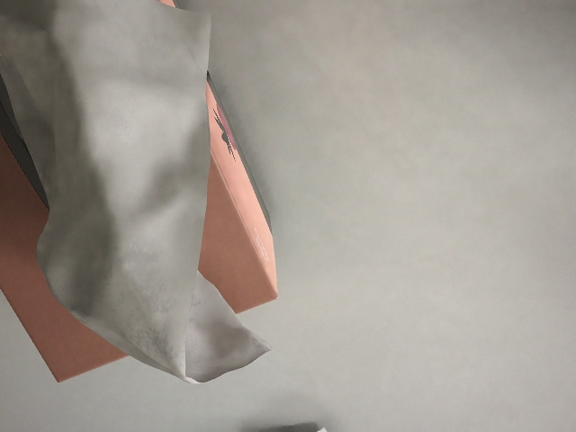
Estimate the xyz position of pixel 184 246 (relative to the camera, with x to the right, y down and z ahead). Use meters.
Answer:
(-0.029, 0.008, 0.168)

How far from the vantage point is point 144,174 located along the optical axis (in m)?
0.18

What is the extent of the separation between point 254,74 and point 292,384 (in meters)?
0.22

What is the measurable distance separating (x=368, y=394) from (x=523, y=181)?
188 millimetres

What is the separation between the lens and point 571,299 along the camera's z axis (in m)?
0.43

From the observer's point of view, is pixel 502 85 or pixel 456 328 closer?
pixel 502 85

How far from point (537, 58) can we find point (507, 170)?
0.07 metres

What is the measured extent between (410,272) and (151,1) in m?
0.27

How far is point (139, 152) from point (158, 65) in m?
0.04

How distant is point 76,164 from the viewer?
0.555 feet

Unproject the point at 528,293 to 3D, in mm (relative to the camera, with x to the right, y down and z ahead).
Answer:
(171, 55, 430)

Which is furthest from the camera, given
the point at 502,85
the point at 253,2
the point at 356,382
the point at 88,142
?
the point at 356,382

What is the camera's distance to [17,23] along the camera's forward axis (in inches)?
7.03

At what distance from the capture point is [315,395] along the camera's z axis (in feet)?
1.46

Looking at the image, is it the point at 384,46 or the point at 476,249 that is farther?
the point at 476,249

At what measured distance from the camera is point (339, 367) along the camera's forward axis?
0.44m

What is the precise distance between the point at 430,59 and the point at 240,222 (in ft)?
0.59

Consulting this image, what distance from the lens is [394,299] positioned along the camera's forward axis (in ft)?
1.39

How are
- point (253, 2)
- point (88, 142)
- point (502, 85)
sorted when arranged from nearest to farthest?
point (88, 142) < point (253, 2) < point (502, 85)

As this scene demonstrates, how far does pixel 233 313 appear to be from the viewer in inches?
9.35

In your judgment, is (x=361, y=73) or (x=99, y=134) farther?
(x=361, y=73)

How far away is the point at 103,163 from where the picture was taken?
0.545 ft

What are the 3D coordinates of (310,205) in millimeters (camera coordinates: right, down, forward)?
(15, -7, 400)
